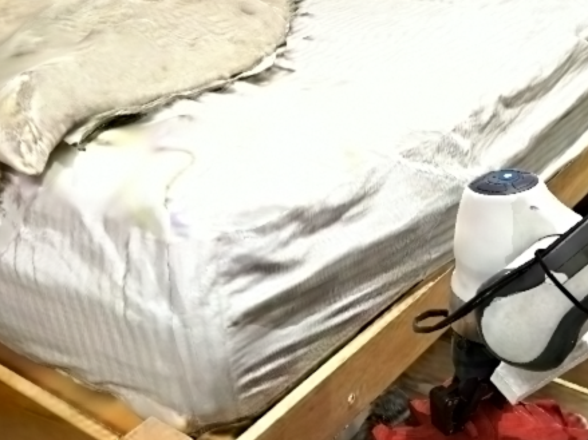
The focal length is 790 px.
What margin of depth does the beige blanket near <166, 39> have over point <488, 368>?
39.8 cm
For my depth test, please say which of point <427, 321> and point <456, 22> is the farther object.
Point <456, 22>
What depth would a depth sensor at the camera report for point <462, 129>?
112.9 cm
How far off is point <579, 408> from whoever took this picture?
125.4 cm
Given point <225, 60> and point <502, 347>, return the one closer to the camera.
Point <502, 347>
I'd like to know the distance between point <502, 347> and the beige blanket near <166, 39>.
77.5 cm
